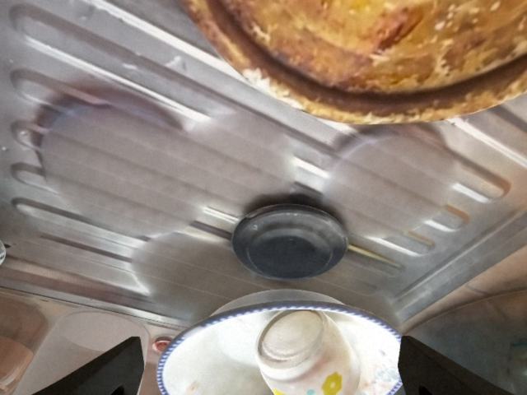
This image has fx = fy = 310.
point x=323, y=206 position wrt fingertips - 4 centimeters right; 1 centimeter up; 13 centimeters forward
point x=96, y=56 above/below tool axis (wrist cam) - 11 centimeters up
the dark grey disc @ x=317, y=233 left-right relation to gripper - right
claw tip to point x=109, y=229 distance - 18 centimeters
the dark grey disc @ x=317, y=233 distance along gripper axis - 12 centimeters
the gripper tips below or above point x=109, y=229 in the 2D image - below
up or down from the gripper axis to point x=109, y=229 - down
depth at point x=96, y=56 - 16 centimeters
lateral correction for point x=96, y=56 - left
